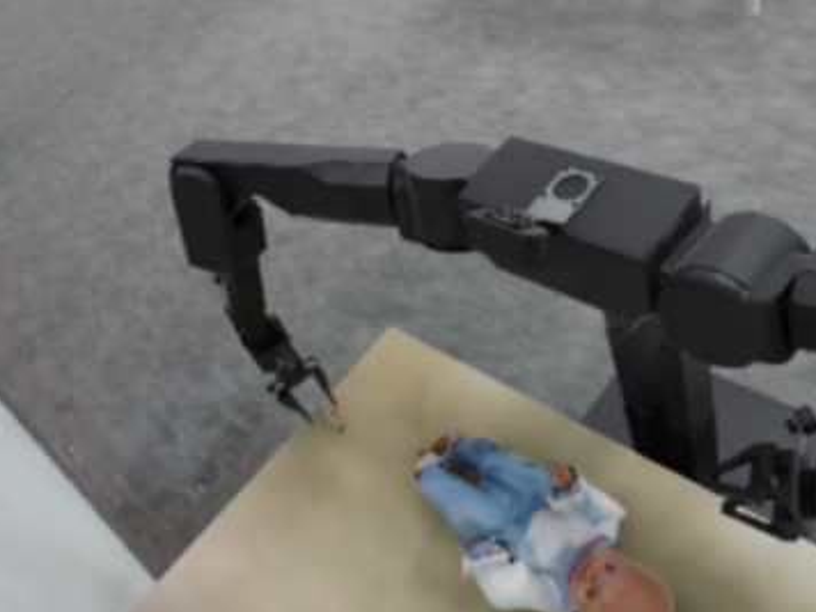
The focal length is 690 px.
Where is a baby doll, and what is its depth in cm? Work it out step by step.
Location: (587, 583)
Opposite edges: (520, 609), (568, 463)
Span in pixels = √((568 - 520)² + (609 - 463)²) = 154 px
True span ≈ 21.0 cm
Depth = focal length · true span / span in pixels = 690 · 21.0 / 154 = 94.1 cm
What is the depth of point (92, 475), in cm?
247.2
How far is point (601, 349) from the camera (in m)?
2.121
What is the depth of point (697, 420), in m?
1.211
